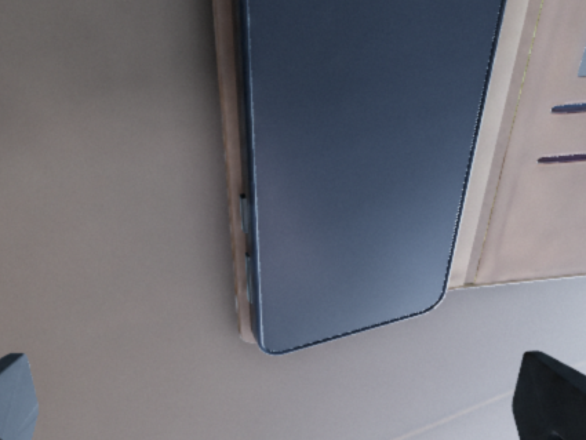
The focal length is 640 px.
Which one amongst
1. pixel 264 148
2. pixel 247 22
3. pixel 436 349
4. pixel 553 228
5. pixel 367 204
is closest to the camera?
pixel 247 22

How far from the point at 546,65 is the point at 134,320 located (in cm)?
16.4

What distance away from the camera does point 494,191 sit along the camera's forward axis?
0.241m

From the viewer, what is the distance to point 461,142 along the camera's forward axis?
0.682 ft

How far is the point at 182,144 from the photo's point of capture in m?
0.189

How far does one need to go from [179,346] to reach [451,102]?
13.1 cm

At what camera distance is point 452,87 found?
193 millimetres

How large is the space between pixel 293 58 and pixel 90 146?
0.062 m

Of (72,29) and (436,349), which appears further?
(436,349)

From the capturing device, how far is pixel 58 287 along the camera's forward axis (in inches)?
8.00

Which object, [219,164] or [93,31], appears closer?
[93,31]

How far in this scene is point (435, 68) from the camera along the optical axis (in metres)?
0.187

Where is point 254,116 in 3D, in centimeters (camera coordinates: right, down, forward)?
(-1.1, -2.8, 17.5)

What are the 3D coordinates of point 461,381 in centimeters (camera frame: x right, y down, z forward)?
(8.6, 8.3, 32.7)

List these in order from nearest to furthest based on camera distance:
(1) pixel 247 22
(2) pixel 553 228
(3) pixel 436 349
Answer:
(1) pixel 247 22, (2) pixel 553 228, (3) pixel 436 349

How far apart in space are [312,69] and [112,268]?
0.301 feet

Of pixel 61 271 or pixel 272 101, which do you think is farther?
pixel 61 271

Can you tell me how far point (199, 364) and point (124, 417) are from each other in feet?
0.121

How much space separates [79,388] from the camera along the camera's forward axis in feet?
0.764

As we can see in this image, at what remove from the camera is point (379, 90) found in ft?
0.605

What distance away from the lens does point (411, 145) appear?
7.91 inches

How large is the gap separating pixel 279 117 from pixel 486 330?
0.594 feet

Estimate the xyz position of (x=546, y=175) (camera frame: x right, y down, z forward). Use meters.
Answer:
(0.095, -0.017, 0.240)
